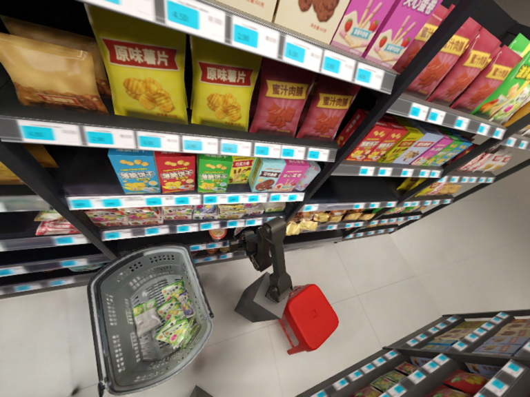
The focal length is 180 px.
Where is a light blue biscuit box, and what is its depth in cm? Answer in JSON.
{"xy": [259, 182], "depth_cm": 63.6}
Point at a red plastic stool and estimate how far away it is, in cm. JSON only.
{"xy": [299, 310], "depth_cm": 99.3}
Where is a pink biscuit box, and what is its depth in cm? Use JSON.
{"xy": [288, 174], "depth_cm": 63.5}
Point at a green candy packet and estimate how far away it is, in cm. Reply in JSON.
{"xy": [173, 304], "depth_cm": 99.8}
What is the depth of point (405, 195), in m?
1.121
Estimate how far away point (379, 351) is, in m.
1.248
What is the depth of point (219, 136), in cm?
44.1
